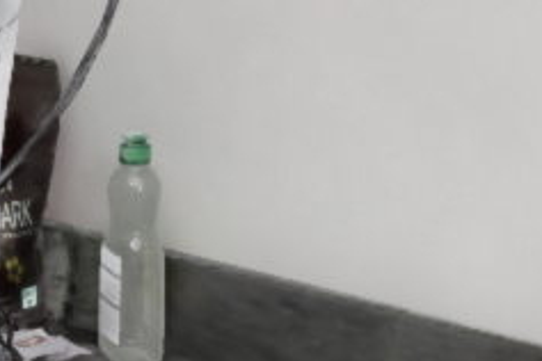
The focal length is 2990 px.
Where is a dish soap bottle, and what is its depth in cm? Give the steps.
Location: (136, 289)
Edges: (100, 266), (164, 266)
Span in the image = 164 − 100 = 64 px
Real span ≈ 6.5 cm
Distance from the camera = focal length × real span ÷ span in the image = 2990 × 6.5 ÷ 64 = 303.7 cm
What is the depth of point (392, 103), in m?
2.736
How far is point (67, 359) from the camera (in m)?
2.925
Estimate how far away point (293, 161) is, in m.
2.822
